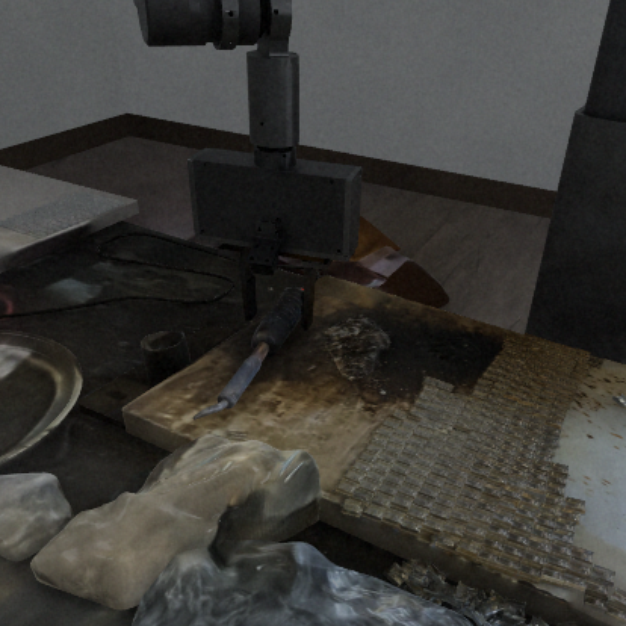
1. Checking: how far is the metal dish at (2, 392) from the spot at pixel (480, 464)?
~49.2 centimeters
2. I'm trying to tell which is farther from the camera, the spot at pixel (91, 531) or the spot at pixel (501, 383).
the spot at pixel (501, 383)
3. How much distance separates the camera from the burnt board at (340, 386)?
~67.3 centimeters
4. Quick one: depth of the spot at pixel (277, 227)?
~65.4 centimeters
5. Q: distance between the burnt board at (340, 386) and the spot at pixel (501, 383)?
~17.0 centimeters
